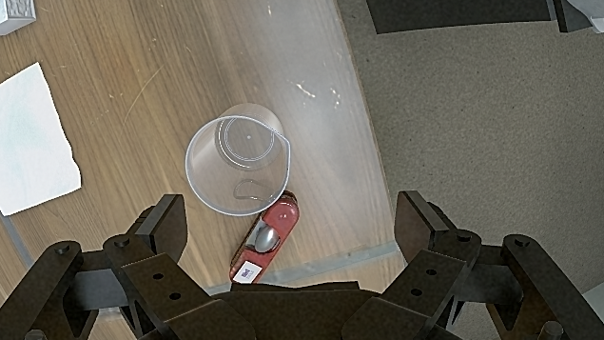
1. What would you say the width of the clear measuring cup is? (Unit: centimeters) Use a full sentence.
The width of the clear measuring cup is 8 cm.
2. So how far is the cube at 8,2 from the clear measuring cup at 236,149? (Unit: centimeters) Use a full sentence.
A straight line from the cube at 8,2 to the clear measuring cup at 236,149 would be 28 cm long.
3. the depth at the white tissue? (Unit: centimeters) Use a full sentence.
The range from the camera to the white tissue is 36 cm.
